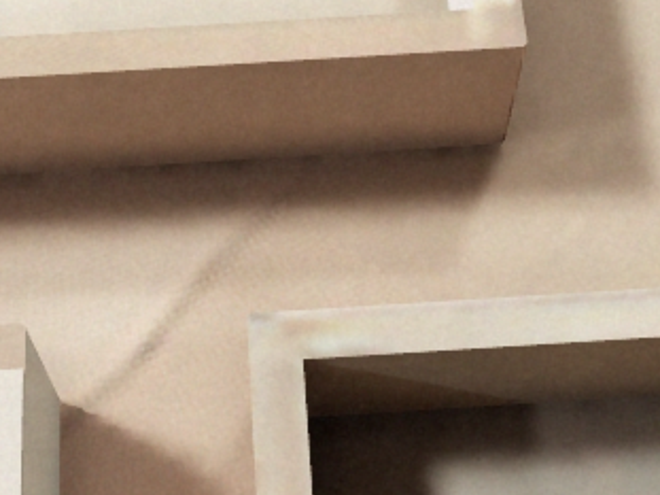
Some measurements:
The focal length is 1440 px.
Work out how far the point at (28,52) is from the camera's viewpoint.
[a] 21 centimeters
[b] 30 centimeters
b
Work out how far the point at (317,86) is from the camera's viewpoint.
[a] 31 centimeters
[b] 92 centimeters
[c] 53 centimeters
a
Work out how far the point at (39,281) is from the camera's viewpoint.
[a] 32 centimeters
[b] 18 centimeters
a
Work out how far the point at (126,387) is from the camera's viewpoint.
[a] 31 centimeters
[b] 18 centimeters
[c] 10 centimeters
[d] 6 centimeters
a
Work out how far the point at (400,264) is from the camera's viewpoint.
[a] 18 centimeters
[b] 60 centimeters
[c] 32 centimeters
c
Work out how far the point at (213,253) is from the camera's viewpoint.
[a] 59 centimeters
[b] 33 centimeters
b
